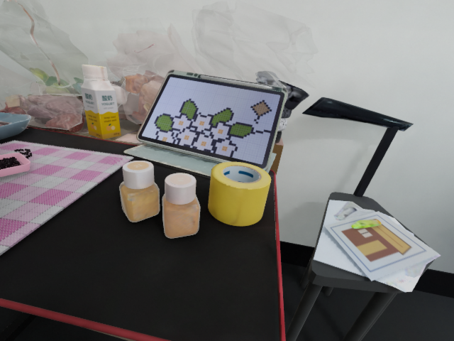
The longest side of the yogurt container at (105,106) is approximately 4.4 in.
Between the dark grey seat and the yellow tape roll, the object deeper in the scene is the dark grey seat.
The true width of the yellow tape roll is 2.5 in.
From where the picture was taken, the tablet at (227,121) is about 14.5 in away.
